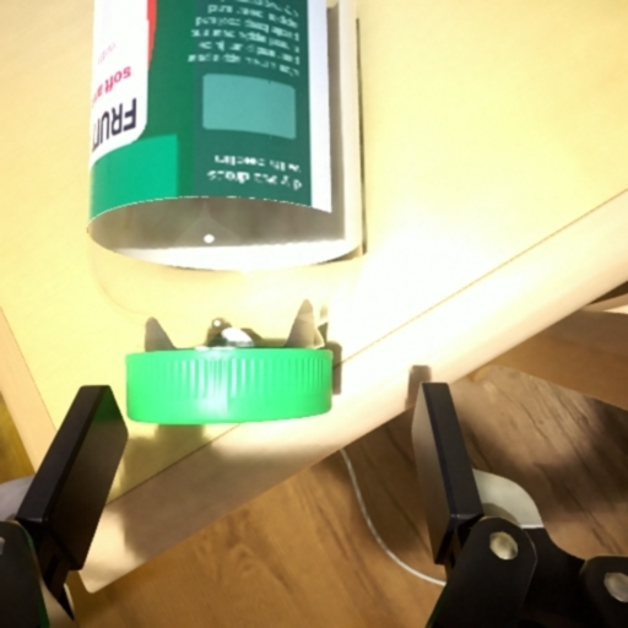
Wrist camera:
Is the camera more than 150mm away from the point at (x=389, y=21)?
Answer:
yep
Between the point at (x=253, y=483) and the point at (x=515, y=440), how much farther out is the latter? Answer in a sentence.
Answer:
The offset in depth of the point at (x=515, y=440) relative to the point at (x=253, y=483) is 697mm.
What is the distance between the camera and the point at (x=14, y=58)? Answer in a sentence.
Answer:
The distance from the camera to the point at (x=14, y=58) is 222mm.
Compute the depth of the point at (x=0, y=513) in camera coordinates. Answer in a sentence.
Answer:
The photo places the point at (x=0, y=513) at a depth of 98mm.
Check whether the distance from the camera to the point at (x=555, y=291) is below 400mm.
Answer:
yep
